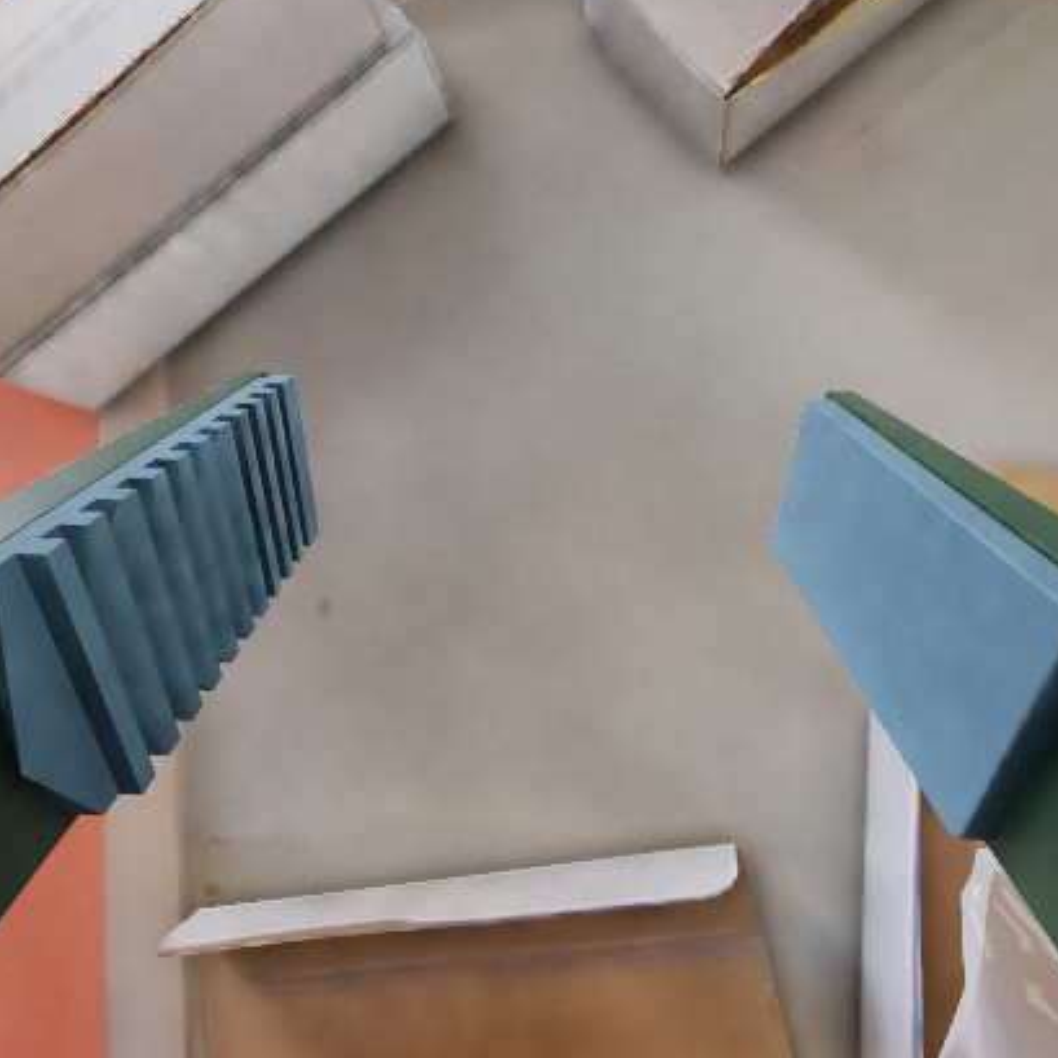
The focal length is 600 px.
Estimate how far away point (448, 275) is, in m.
0.264
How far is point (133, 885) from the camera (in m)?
0.254
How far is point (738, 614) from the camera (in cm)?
22.2
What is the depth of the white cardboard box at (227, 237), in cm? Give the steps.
Physical size ≈ 21.9 cm
Opposite edges: (76, 406), (417, 28)
Size in the image = sqrt((417 - 76)^2 + (406 - 28)^2) = 509 px
Depth = focal length * physical size / size in the image = 600 * 21.9 / 509 = 25.8 cm
